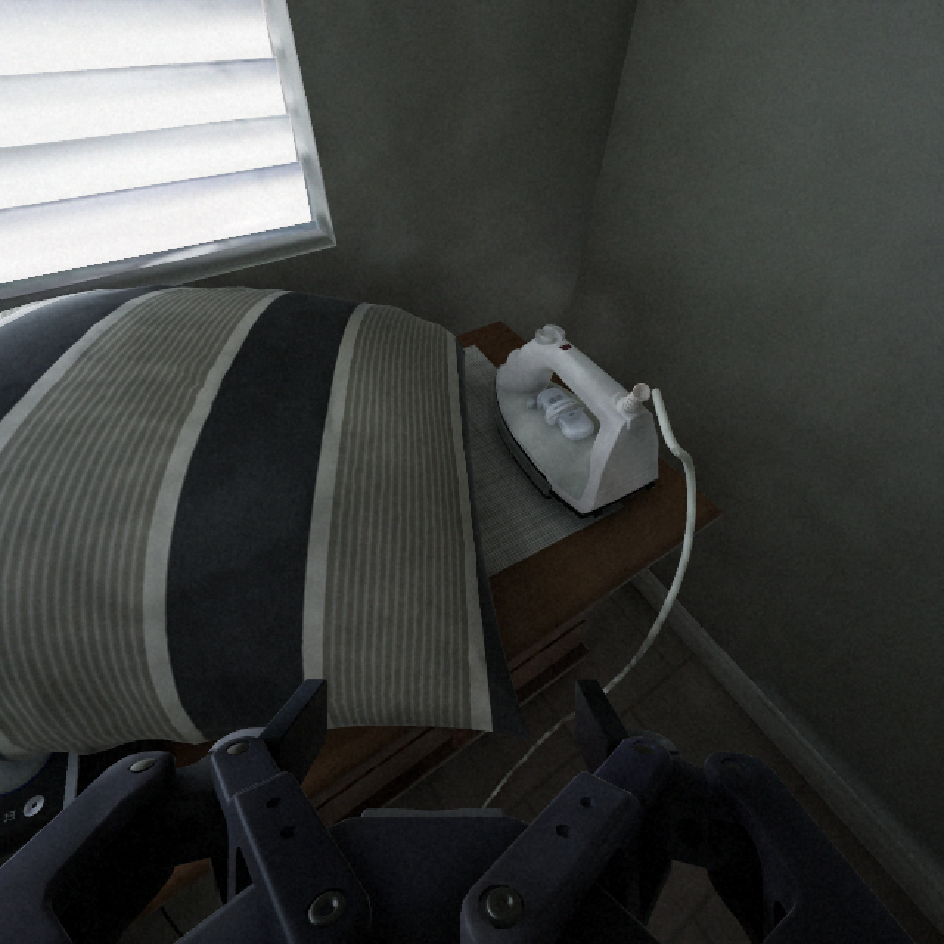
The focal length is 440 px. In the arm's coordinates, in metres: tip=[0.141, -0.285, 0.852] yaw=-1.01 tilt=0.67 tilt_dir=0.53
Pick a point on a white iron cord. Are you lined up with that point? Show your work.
White iron cord: at (691, 490)
Where the gripper would land if lowered vertically: (456, 797)
Offset right in the image ≈ 0.175 m
Offset up in the image ≈ 0.158 m
Image right, in the arm's axes = (cos(yaw), sin(yaw)) = (cos(-1.01), sin(-1.01)) = (0.532, -0.847)
Image up, in the arm's axes = (-sin(yaw), cos(yaw)) = (0.847, 0.532)
Move = offset right × image right + offset up × image up = 0.175 × (0.532, -0.847) + 0.158 × (0.847, 0.532) = (0.227, -0.064) m
Goal = tip + move = (0.141, -0.285) + (0.227, -0.064) = (0.368, -0.349) m
Distance to move = √(0.227² + (-0.064)²) = 0.236 m
Lined up (within 0.02 m)? 0.236 ≥ 0.02, so no
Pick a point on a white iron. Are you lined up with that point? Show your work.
White iron: at (556, 449)
Where the gripper would land if lowered vertically: (456, 797)
Offset right in the image ≈ 0.101 m
Offset up in the image ≈ 0.270 m
Image right, in the arm's axes = (cos(yaw), sin(yaw)) = (cos(-1.01), sin(-1.01)) = (0.532, -0.847)
Image up, in the arm's axes = (-sin(yaw), cos(yaw)) = (0.847, 0.532)
Move = offset right × image right + offset up × image up = 0.101 × (0.532, -0.847) + 0.270 × (0.847, 0.532) = (0.282, 0.058) m
Goal = tip + move = (0.141, -0.285) + (0.282, 0.058) = (0.423, -0.227) m
Distance to move = √(0.282² + 0.058²) = 0.288 m
Lined up (within 0.02 m)? 0.288 ≥ 0.02, so no
